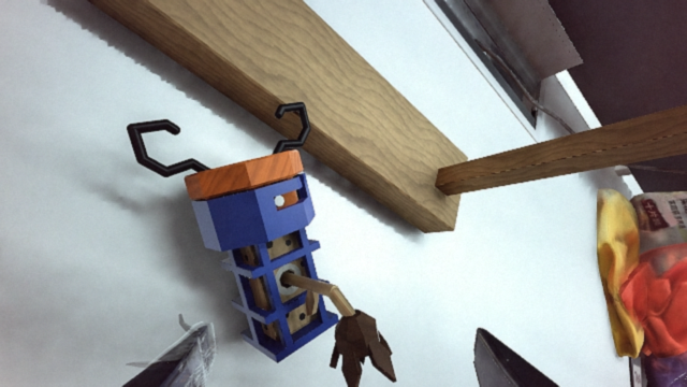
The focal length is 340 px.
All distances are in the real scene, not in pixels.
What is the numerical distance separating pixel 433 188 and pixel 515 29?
0.326 meters

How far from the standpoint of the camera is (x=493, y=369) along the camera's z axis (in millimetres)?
80

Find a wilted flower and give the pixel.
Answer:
(356,332)

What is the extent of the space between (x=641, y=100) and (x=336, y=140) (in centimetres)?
55.4

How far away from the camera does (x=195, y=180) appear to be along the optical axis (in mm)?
148

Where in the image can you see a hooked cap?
[212,177]

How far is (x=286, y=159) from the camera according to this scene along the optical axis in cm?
15.5

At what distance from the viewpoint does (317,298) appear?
0.509 feet

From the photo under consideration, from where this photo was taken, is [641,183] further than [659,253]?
Yes

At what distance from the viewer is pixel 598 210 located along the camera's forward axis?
1.823 feet

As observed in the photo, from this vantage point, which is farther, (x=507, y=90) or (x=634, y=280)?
(x=634, y=280)

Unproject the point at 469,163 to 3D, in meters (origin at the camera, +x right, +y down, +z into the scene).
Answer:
(0.089, -0.021, 0.243)

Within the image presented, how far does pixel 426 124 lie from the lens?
0.869ft

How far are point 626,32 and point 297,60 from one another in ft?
1.562

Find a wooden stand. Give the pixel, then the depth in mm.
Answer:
(267, 61), 186 mm

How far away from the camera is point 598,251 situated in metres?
0.527

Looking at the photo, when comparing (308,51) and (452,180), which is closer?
(308,51)

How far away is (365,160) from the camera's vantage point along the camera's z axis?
219mm

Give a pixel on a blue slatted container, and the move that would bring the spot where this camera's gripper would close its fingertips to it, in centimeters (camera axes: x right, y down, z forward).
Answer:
(247,225), offset (-4.1, -2.8, 5.5)

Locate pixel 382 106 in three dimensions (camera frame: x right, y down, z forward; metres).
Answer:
(0.027, -0.060, 0.237)

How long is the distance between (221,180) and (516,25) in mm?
458

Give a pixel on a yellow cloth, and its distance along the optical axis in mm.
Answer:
[630,332], 501 mm
